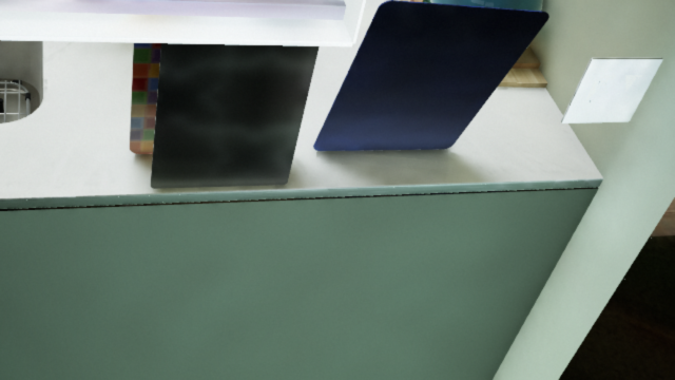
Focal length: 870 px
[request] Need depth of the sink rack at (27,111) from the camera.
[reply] The camera sees the sink rack at (27,111) at a depth of 5.1 ft.
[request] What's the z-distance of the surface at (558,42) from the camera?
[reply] The surface at (558,42) lies at roughly 4.9 ft from the camera.
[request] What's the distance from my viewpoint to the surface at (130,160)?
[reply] Along the camera's viewing axis, the surface at (130,160) is 4.0 ft out.
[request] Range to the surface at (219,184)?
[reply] The depth of the surface at (219,184) is 4.0 ft.
